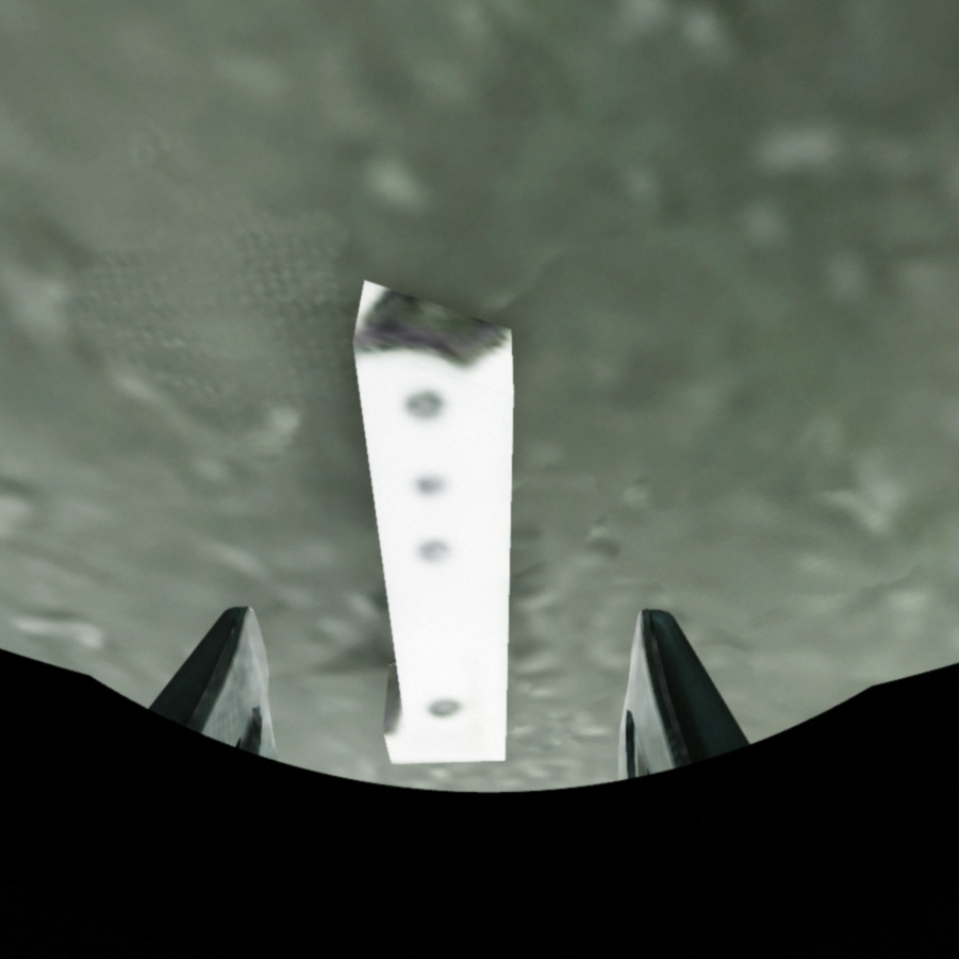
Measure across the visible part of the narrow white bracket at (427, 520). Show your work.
Real size ≈ 1.7 cm
Endpoints: (377, 522), (510, 518)
Size in pixels = √((510 − 377)² + (522 − 518)²) = 133 px
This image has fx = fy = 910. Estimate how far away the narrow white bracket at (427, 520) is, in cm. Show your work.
Distance = focal length × real size / size in pixels = 910 × 1.7 / 133 = 11.6 cm
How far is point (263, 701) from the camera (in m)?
0.12
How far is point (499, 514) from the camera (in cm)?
11.4
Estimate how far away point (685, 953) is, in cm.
1.7
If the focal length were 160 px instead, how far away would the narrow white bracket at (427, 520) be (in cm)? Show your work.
Distance = focal length × real size / size in pixels = 160 × 1.7 / 133 = 2.0 cm
